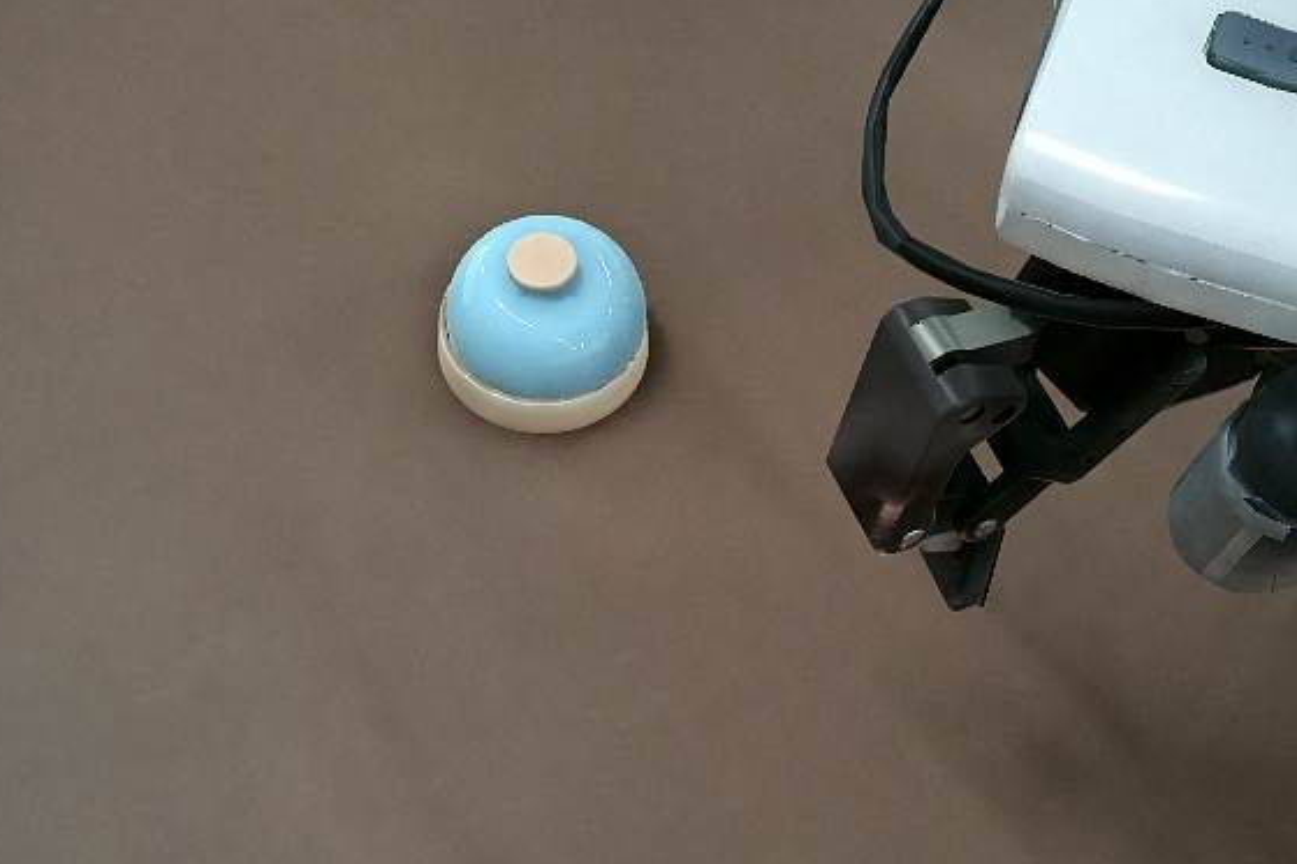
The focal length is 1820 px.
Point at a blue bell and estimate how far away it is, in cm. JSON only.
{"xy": [526, 325], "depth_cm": 52.6}
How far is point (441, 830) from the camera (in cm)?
48.2
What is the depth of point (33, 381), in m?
0.550
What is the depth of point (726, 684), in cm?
50.8
